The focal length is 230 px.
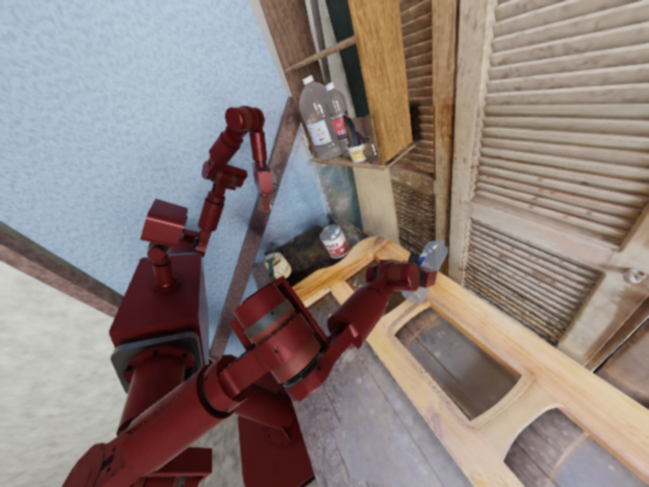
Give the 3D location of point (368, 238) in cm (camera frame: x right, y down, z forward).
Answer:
(20.7, -2.1, 107.5)

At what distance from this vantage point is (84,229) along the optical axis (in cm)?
96.1

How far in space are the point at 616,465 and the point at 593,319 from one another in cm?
33.5

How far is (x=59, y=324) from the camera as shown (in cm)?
110.4

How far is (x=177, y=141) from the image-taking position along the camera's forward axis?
961 mm

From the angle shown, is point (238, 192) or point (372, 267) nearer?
point (372, 267)

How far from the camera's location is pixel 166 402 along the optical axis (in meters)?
0.295

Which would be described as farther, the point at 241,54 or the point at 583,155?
the point at 241,54

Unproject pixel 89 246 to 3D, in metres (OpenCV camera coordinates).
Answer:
(-1.021, 0.011, 0.995)

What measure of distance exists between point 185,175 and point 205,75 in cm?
40.7

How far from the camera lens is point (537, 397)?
0.498 m

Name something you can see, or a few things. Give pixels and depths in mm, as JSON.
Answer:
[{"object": "varnish can", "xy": [342, 246], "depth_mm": 1079}, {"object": "large clear bottle", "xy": [321, 139], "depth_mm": 1001}]

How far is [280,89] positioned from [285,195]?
1.615ft

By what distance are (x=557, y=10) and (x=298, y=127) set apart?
0.888m

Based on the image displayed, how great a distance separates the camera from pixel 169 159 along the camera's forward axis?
97.7 centimetres

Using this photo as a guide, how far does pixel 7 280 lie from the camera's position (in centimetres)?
94.3

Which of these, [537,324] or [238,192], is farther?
[238,192]

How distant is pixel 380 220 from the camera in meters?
1.383
